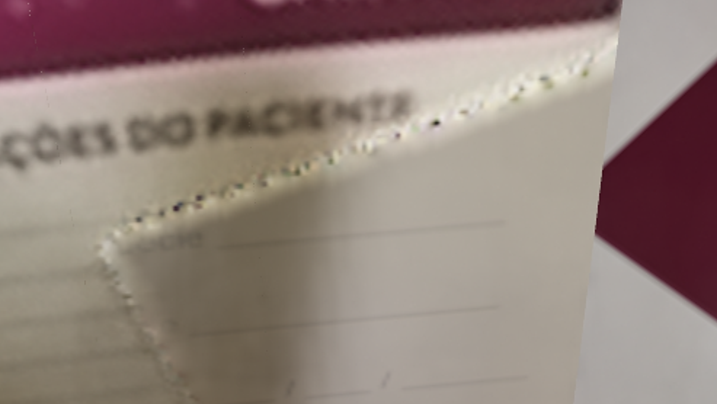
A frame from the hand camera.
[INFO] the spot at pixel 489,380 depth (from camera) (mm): 102
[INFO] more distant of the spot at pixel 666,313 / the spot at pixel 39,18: spot at pixel 666,313
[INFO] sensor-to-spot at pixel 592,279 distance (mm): 97
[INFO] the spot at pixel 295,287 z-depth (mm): 92
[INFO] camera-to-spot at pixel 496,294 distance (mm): 95
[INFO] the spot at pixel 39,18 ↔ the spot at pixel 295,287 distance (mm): 33
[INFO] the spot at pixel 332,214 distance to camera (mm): 88
